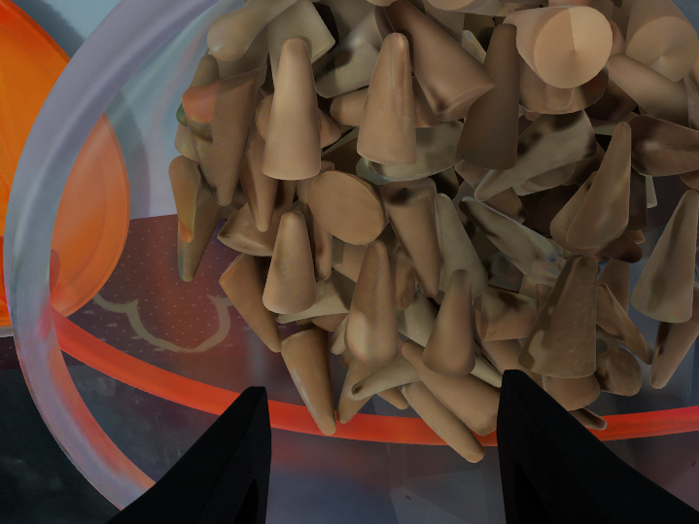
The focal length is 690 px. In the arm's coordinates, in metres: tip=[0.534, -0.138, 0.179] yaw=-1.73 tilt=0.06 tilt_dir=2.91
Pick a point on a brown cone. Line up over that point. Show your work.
Brown cone: at (560, 320)
Where the gripper would land: (381, 161)
Offset right in the picture ≈ 0.054 m
Offset up in the picture ≈ -0.046 m
Picture right, in the arm's axes = (cos(yaw), sin(yaw)) = (cos(-1.73), sin(-1.73)) = (-0.159, -0.987)
Picture up, in the arm's axes = (-sin(yaw), cos(yaw)) = (0.987, -0.159)
Move = offset right × picture right + offset up × picture up = 0.054 × (-0.159, -0.987) + (-0.046) × (0.987, -0.159) = (-0.054, -0.046) m
Goal = tip + move = (0.534, -0.138) + (-0.054, -0.046) = (0.480, -0.184) m
Length of the move = √((-0.054)² + (-0.046)²) = 0.071 m
Lined up before moving (within 0.02 m)? 0.071 ≥ 0.02, so no
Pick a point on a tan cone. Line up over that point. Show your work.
Tan cone: at (383, 347)
Where the gripper would land: (381, 161)
Offset right in the picture ≈ 0.002 m
Offset up in the picture ≈ -0.069 m
Picture right, in the arm's axes = (cos(yaw), sin(yaw)) = (cos(-1.73), sin(-1.73)) = (-0.159, -0.987)
Picture up, in the arm's axes = (-sin(yaw), cos(yaw)) = (0.987, -0.159)
Move = offset right × picture right + offset up × picture up = 0.002 × (-0.159, -0.987) + (-0.069) × (0.987, -0.159) = (-0.068, 0.009) m
Goal = tip + move = (0.534, -0.138) + (-0.068, 0.009) = (0.466, -0.129) m
Length of the move = √((-0.068)² + 0.009²) = 0.069 m
Lined up before moving (within 0.02 m)? 0.069 ≥ 0.02, so no
